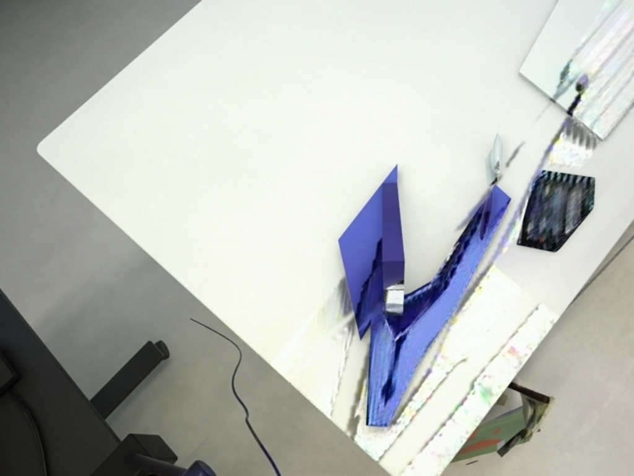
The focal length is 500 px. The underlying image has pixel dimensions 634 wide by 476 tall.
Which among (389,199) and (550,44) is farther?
(550,44)

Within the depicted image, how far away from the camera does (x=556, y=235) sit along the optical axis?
0.632m

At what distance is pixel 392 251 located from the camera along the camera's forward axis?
1.530 feet

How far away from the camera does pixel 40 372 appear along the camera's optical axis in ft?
2.455

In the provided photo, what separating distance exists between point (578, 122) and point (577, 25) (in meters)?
0.169

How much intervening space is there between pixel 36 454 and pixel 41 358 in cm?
13.5

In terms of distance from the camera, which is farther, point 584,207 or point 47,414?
point 47,414

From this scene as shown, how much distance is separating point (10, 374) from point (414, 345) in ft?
1.920

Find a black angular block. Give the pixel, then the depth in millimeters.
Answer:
(562, 214), 640 millimeters

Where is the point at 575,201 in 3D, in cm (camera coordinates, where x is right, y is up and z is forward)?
(33.4, 4.8, 64.5)

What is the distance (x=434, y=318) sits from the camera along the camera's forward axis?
59.3cm

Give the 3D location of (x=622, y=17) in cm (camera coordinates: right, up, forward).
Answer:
(45.2, 32.6, 73.9)

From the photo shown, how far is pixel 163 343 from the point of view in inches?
59.75

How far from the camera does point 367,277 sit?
2.045 feet

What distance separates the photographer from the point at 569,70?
71.7 centimetres

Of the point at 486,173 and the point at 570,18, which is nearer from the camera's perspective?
the point at 486,173

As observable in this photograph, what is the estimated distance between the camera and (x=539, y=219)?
2.107 feet

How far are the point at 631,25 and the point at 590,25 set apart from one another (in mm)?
55

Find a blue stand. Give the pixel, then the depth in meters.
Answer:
(411, 322), 0.591 meters
